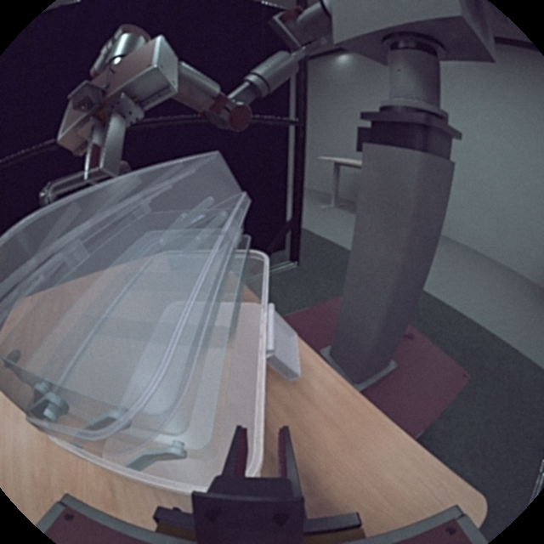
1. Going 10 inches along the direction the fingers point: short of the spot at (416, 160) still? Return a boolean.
False
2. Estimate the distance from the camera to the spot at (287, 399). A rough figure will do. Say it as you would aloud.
Ten inches.
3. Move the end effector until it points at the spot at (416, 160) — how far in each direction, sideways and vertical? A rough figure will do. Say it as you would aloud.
Right: nine inches, then up: eleven inches.
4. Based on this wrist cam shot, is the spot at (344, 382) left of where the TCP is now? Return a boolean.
False
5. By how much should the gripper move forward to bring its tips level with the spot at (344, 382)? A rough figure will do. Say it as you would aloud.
Six inches.
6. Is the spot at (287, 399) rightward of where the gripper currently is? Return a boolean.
True
